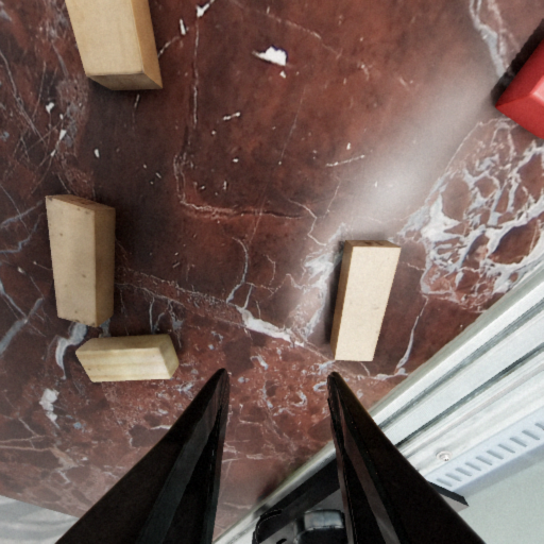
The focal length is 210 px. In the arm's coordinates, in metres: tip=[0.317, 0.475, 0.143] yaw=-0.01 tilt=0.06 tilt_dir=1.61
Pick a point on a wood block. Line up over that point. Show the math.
Wood block: at (87, 220)
Where the gripper would land: (279, 318)
Offset right in the picture ≈ -0.096 m
Offset up in the picture ≈ 0.069 m
Picture right, in the arm's axes = (cos(yaw), sin(yaw)) = (cos(-0.01), sin(-0.01)) = (1.000, -0.010)
Picture up, in the arm's axes = (-sin(yaw), cos(yaw)) = (0.010, 1.000)
Move = offset right * picture right + offset up * picture up = -0.096 * (1.000, -0.010) + 0.069 * (0.010, 1.000) = (-0.095, 0.070) m
Goal = tip + move = (0.317, 0.475) + (-0.095, 0.070) = (0.222, 0.545) m
Distance to move = sqrt((-0.095)^2 + 0.070^2) = 0.118 m
Lined up to begin with (within 0.02 m)? 0.118 >= 0.02, so no
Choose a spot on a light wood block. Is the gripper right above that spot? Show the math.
Light wood block: at (133, 354)
Where the gripper would land: (279, 318)
Offset right in the picture ≈ -0.097 m
Offset up in the picture ≈ -0.018 m
Picture right, in the arm's axes = (cos(yaw), sin(yaw)) = (cos(-0.01), sin(-0.01)) = (1.000, -0.010)
Picture up, in the arm's axes = (-sin(yaw), cos(yaw)) = (0.010, 1.000)
Move = offset right * picture right + offset up * picture up = -0.097 * (1.000, -0.010) + (-0.018) * (0.010, 1.000) = (-0.097, -0.017) m
Goal = tip + move = (0.317, 0.475) + (-0.097, -0.017) = (0.220, 0.458) m
Distance to move = sqrt((-0.097)^2 + (-0.017)^2) = 0.098 m
Lined up (within 0.02 m)? 0.098 >= 0.02, so no
